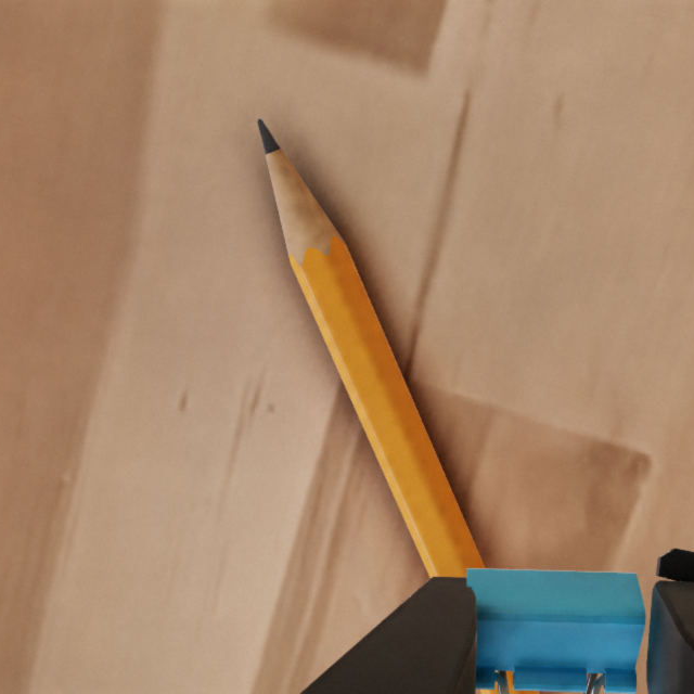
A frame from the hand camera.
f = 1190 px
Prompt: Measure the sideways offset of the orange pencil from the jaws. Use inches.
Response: 1.0 to the left

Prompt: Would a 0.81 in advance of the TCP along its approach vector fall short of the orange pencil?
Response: Yes.

